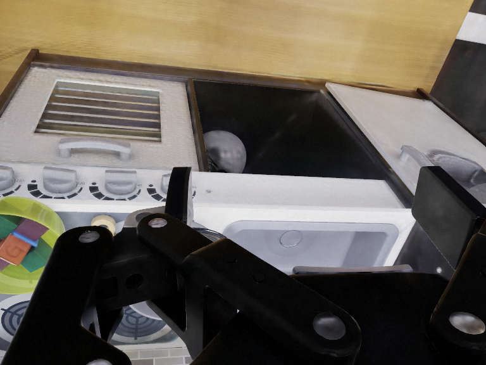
check: width of the hob knob near x=113, y=180 < 0.83 inches? (Y/N) -> N.
How far is the hob knob near x=113, y=180 from me, looking through this camera? Roughly is fine. Tell me briefly. -> About 21 inches.
From the camera, how far is the orange-brown block near x=14, y=254? Roughly is fine. Answer in a sentence. -> I'd say 18 inches.
